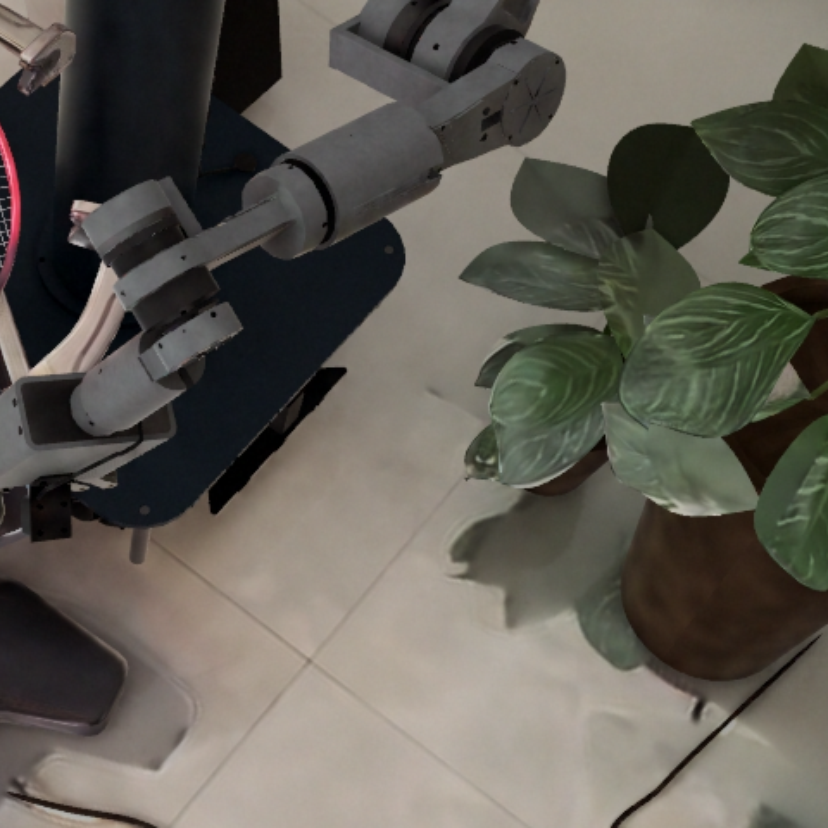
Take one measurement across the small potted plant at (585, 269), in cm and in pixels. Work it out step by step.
Actual size: about 47.2 cm
Edge pixels: (474, 479), (665, 122)
Size in the image = sqrt((665 - 474)^2 + (479 - 122)^2) = 405 px
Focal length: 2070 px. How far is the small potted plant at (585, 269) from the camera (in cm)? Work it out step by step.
Distance from the camera = focal length * actual size / size in the image = 2070 * 47.2 / 405 = 241.2 cm
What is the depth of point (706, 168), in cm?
237.9
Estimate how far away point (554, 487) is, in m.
2.58
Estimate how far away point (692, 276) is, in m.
2.29
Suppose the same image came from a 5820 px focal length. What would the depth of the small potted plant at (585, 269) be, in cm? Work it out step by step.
Distance from the camera = focal length * actual size / size in the image = 5820 * 47.2 / 405 = 678.3 cm
